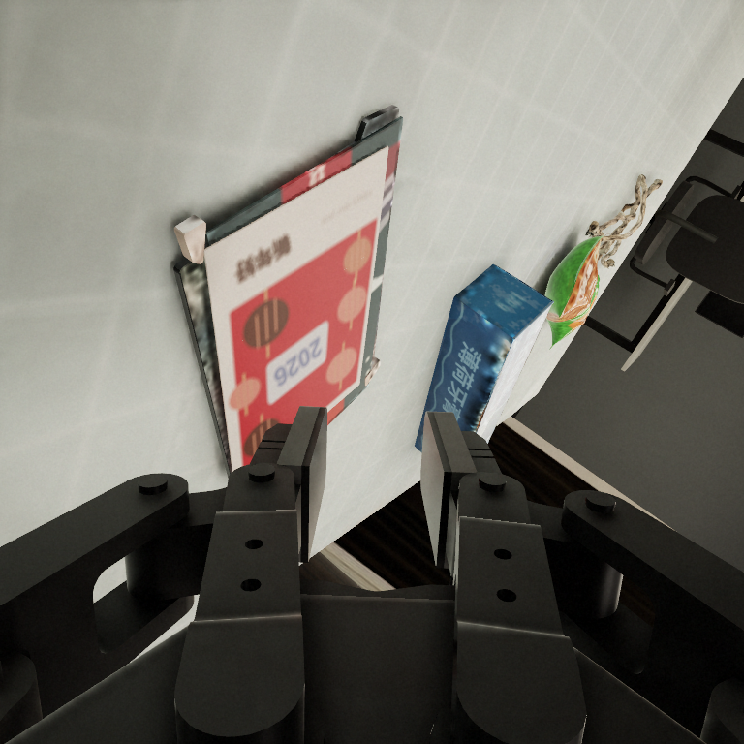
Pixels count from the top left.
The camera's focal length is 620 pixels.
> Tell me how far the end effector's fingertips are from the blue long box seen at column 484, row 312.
The distance from the fingertips to the blue long box seen at column 484, row 312 is 28.0 centimeters.
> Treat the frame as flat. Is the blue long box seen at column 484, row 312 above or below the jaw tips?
In the frame, the blue long box seen at column 484, row 312 is above the jaw tips.
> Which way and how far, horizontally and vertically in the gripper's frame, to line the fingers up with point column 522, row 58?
The in-plane displacement from the gripper axis to point column 522, row 58 amounts to 7.0 centimeters to the right and 12.1 centimeters up.
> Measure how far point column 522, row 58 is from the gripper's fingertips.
Distance from the fingertips to point column 522, row 58: 23.5 centimeters.
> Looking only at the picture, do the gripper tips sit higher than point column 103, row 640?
Yes.
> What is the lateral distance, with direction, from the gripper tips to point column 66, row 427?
For the fingers to line up with point column 66, row 427, the hand should shift 9.8 centimeters to the left.
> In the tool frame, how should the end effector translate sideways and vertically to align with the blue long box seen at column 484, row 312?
The in-plane displacement from the gripper axis to the blue long box seen at column 484, row 312 amounts to 7.3 centimeters to the right and 2.0 centimeters down.
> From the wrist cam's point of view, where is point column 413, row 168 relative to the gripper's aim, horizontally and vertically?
The lateral and vertical move bringing the gripper in line with point column 413, row 168 is 1.7 centimeters to the right and 7.0 centimeters up.
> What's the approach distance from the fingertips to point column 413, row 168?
The approach depth from the fingertips to point column 413, row 168 is about 14.7 centimeters.
